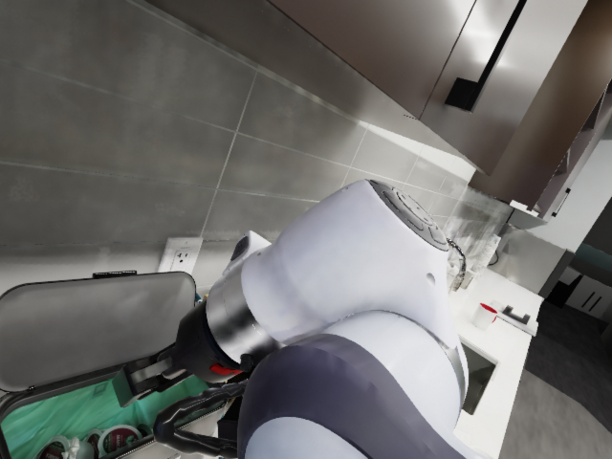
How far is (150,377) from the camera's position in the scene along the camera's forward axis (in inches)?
12.20

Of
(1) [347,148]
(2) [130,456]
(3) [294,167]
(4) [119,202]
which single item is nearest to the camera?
(2) [130,456]

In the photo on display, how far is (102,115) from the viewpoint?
17.17 inches

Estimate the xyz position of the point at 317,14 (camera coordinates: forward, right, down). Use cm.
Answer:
(19.3, 0.6, -11.4)

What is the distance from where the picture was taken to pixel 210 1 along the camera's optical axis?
0.28 metres

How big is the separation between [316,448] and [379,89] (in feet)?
0.78

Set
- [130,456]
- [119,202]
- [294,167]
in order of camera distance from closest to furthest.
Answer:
[130,456], [119,202], [294,167]

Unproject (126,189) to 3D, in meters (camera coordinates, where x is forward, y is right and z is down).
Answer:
(0.504, -0.252, -0.056)

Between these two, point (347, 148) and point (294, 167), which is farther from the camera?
point (347, 148)

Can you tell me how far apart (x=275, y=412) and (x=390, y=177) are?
106.6 centimetres

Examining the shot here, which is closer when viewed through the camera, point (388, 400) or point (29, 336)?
point (388, 400)

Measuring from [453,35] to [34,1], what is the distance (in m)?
0.39

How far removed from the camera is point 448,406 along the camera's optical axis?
193 millimetres

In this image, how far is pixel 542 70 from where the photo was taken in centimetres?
61.6

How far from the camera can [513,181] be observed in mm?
1807

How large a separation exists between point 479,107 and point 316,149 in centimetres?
38.4

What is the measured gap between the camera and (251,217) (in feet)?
2.41

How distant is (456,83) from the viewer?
0.37 metres

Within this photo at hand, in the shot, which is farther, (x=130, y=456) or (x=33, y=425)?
(x=33, y=425)

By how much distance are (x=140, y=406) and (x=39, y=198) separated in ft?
1.01

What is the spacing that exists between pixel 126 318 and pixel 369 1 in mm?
429

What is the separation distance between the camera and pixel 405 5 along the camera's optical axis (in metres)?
0.25

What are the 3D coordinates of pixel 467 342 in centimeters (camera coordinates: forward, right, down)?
(156.7, 69.0, 48.6)
